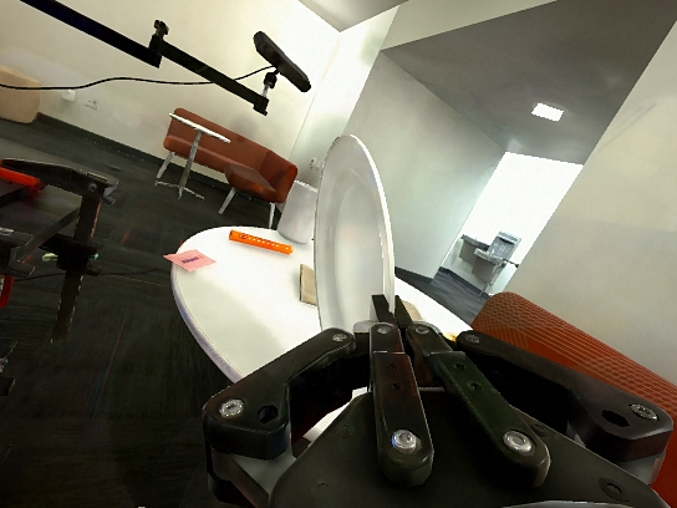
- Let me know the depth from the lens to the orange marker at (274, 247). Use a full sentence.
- The estimated depth of the orange marker at (274, 247) from the camera is 56.8 centimetres.
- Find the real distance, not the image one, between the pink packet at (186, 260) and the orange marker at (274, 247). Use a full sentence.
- In the real scene, the pink packet at (186, 260) and the orange marker at (274, 247) are separated by 19.6 centimetres, point to point.
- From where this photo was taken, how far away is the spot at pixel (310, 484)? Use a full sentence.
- From the viewpoint of this photo, the spot at pixel (310, 484) is 6.5 centimetres away.
